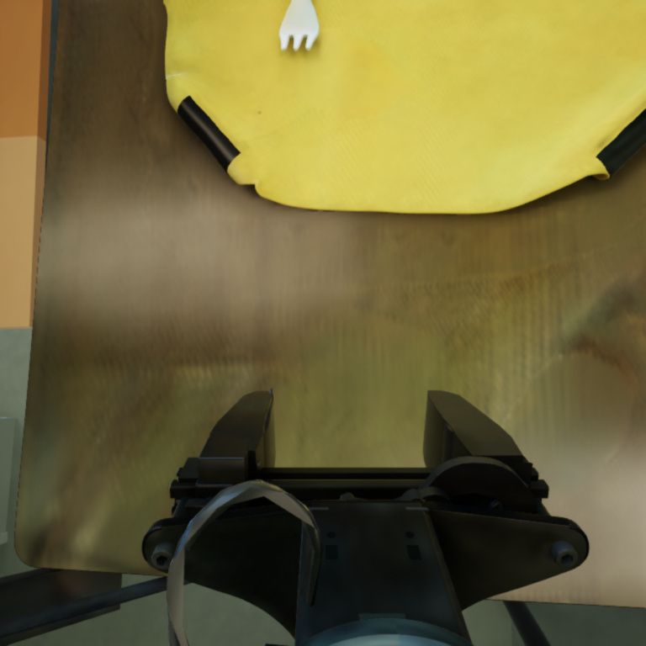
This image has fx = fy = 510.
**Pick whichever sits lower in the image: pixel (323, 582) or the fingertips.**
Pixel (323, 582).

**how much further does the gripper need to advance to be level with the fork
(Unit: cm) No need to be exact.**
Around 16 cm.

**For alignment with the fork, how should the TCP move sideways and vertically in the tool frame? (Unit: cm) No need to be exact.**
Left: 2 cm and up: 18 cm.

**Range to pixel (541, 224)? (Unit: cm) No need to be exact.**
Around 26 cm.

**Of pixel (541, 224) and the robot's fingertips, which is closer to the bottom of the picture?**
The robot's fingertips.

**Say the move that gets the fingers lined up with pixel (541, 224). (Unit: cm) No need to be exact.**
Right: 10 cm and up: 6 cm.

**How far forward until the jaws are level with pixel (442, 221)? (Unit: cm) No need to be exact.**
Around 11 cm.

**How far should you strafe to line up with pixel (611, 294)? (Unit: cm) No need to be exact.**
Right: 13 cm.

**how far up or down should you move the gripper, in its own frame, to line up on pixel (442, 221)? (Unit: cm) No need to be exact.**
Up: 6 cm.

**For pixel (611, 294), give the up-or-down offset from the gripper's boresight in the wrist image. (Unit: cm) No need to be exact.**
Up: 3 cm.

